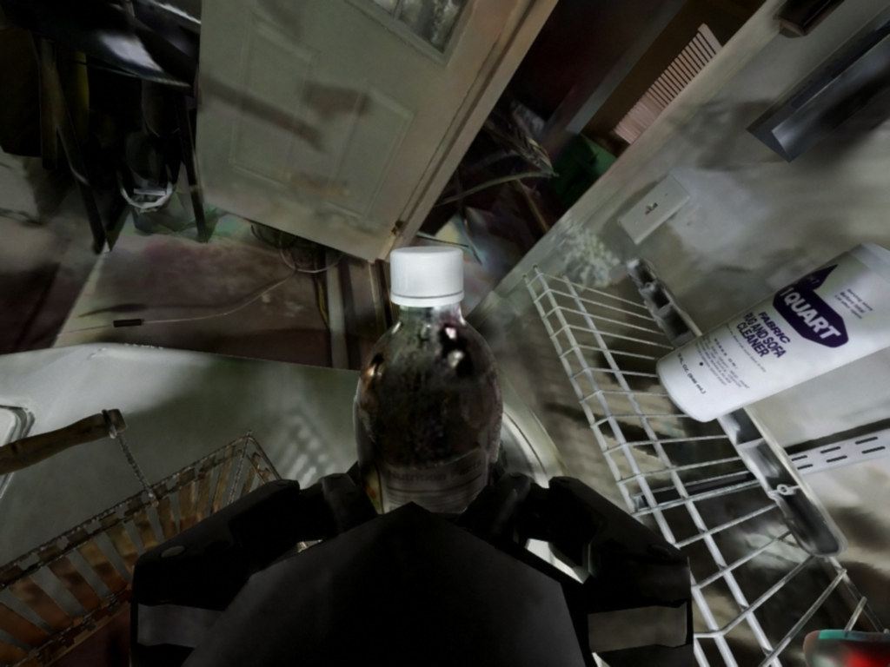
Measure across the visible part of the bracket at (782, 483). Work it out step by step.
Actual span ≈ 4.1 cm
Edges: (767, 494), (799, 472)
Apparent span = √((799 - 767)² + (494 - 472)²) = 39 px
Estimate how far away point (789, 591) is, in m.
0.427
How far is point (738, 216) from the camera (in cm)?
52.1
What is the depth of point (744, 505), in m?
0.472
